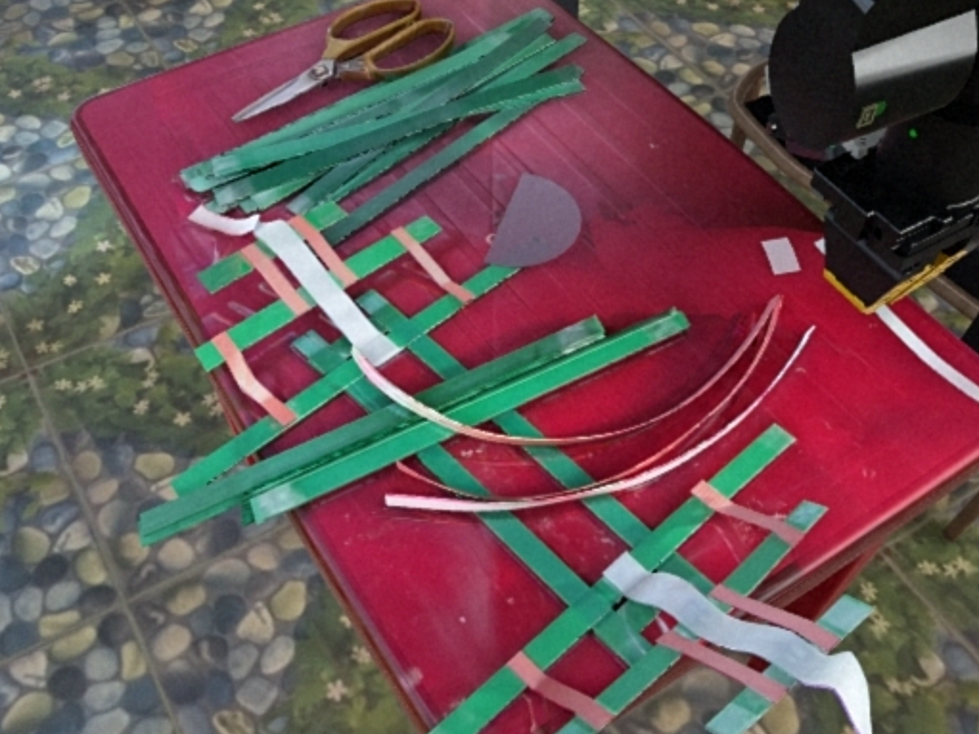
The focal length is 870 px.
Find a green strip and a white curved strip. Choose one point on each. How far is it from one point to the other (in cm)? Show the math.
Green strip: pixel (175, 512), depth ≈ 49.3 cm
White curved strip: pixel (395, 503), depth ≈ 50.1 cm
Offset in the image plane ≈ 12.4 cm
Depth offset = 50.1 - 49.3 = 0.8 cm
Straight-line distance = √(offset in the image plane² + depth offset²) = √(12.4² + 0.8²) = 12.4 cm
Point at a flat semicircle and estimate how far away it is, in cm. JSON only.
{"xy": [545, 225], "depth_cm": 62.4}
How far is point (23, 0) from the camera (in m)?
1.644
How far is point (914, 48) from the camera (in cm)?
34.0
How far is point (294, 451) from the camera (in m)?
0.515
